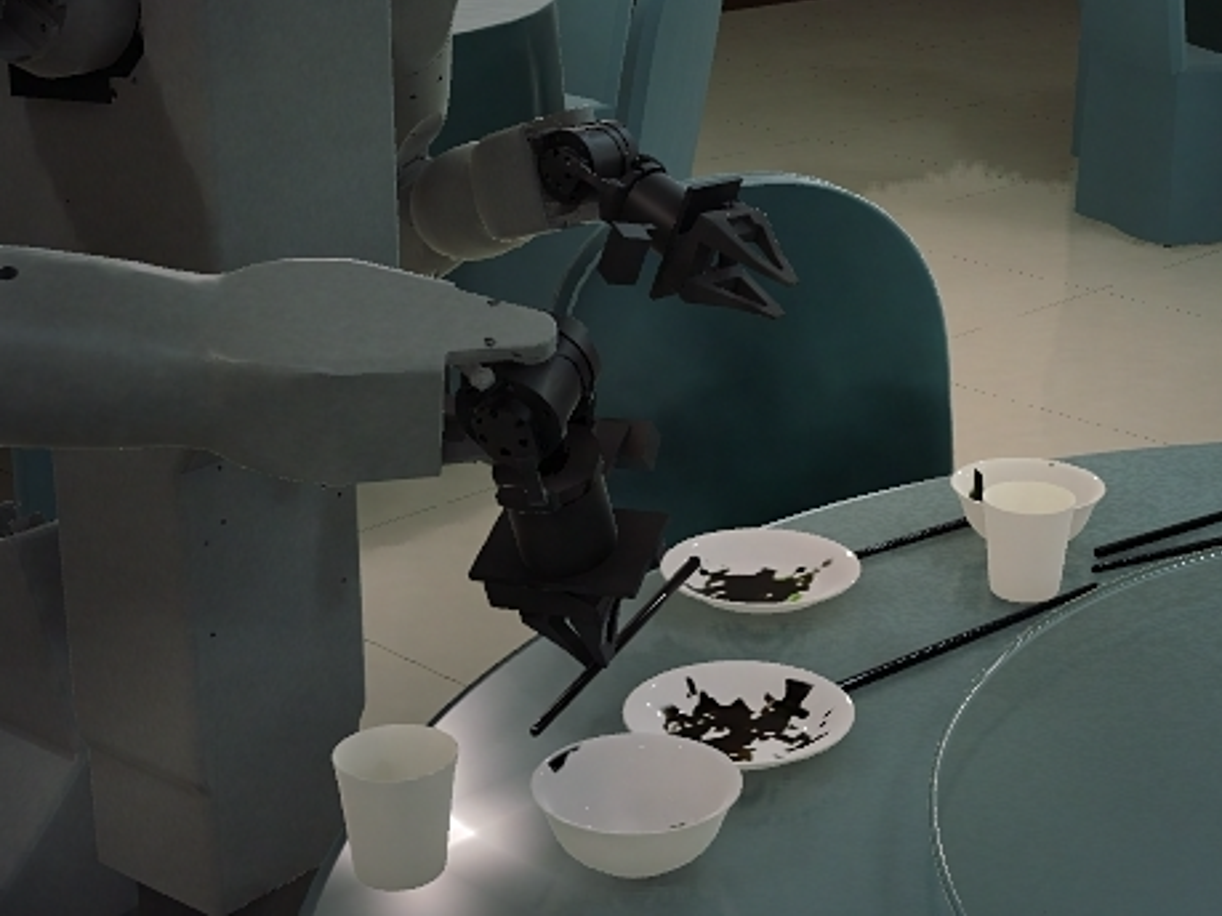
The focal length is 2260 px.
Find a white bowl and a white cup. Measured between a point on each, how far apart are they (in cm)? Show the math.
White bowl: at (624, 813), depth ≈ 129.2 cm
White cup: at (384, 824), depth ≈ 120.2 cm
Gap across the image ≈ 11.9 cm
Depth gap = 129.2 - 120.2 = 9.0 cm
Distance = √(gap across the image² + depth gap²) = √(11.9² + 9.0²) = 14.9 cm
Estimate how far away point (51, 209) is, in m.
1.70
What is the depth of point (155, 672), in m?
1.77
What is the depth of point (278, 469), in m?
1.21
